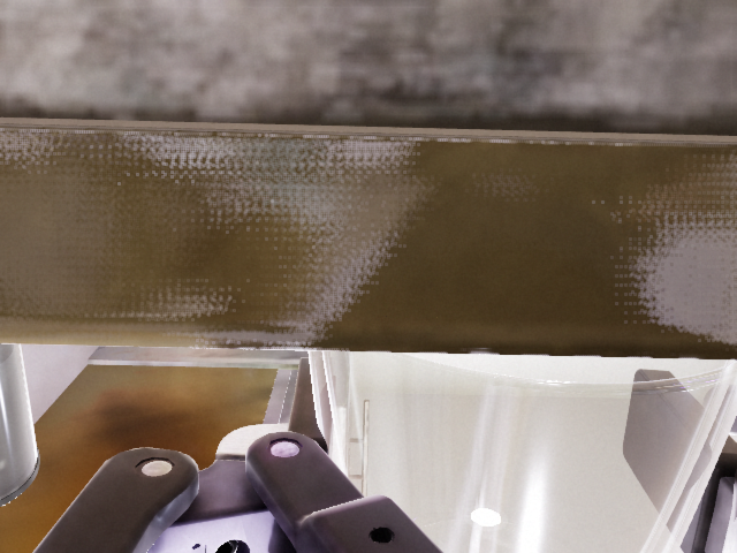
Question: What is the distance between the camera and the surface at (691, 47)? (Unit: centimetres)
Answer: About 6.8 centimetres.

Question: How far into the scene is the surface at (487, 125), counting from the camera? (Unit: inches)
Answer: 2.8 inches or so.

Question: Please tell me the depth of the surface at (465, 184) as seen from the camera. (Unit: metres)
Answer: 0.065 metres from the camera.

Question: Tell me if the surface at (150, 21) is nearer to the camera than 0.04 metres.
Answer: no

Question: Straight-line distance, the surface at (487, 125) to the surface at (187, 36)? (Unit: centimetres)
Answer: My estimate is 2.9 centimetres.

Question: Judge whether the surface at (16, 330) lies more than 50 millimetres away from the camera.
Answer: yes

